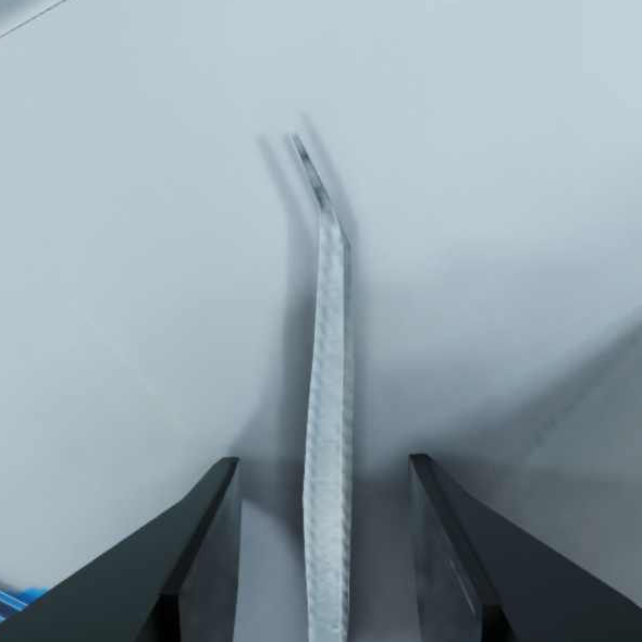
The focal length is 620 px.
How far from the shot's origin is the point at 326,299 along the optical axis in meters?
0.14

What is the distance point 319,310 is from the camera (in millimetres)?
140

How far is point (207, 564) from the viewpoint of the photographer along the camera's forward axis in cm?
11.6

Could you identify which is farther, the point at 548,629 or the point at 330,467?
the point at 330,467

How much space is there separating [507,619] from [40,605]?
0.228 ft

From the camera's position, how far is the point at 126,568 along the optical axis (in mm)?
104

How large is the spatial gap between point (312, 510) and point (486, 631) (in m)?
0.07

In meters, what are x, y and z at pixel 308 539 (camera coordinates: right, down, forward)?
(-0.003, 0.056, 0.159)

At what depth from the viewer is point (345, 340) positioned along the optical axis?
0.15 metres

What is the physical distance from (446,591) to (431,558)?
0.01m

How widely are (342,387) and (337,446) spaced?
16 millimetres

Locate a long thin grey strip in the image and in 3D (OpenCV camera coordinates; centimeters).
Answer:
(326,394), at (0.1, 1.7, 14.7)

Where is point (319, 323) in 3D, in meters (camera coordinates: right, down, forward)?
(0.000, 0.001, 0.141)

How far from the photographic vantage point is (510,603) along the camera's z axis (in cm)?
9.3

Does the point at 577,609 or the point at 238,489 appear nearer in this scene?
the point at 577,609

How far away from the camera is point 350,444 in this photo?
0.507 feet

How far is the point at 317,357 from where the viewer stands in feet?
0.47

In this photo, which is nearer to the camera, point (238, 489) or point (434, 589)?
point (434, 589)
